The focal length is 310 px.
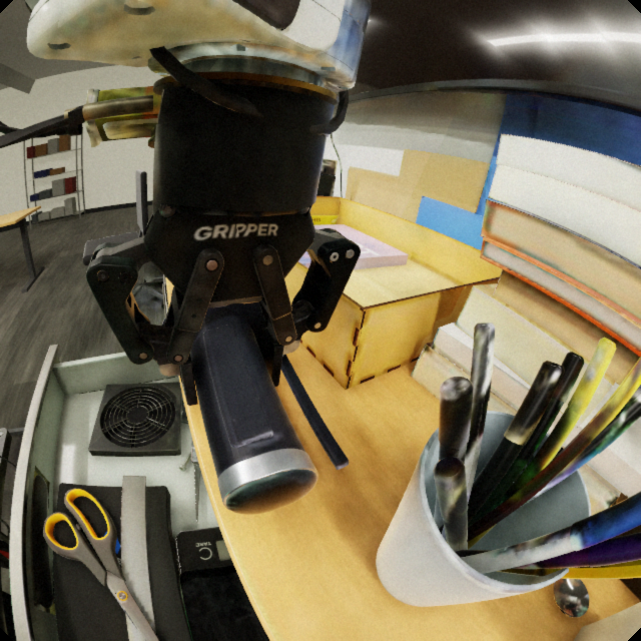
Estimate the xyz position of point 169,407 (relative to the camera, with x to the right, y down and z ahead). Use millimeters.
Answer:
(-212, 122, 384)

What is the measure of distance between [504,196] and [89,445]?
52.4cm

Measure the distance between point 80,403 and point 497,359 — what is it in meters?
0.53

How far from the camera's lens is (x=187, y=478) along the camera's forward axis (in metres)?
0.30

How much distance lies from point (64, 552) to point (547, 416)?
0.36 m

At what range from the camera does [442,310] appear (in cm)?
28.1

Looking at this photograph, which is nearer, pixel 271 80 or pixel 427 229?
pixel 271 80

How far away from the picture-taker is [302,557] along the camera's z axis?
5.10 inches

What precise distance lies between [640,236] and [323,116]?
19.7 centimetres

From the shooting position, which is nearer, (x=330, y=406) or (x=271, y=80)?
(x=271, y=80)

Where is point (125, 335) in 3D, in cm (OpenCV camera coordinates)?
(-9.2, 0.7, 12.4)

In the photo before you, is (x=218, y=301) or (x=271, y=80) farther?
(x=218, y=301)

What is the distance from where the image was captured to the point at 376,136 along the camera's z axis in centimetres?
111.4

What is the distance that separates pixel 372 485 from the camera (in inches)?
6.90

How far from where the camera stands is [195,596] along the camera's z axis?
0.17 metres

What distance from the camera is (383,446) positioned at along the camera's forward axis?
204mm

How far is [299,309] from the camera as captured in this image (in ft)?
0.61
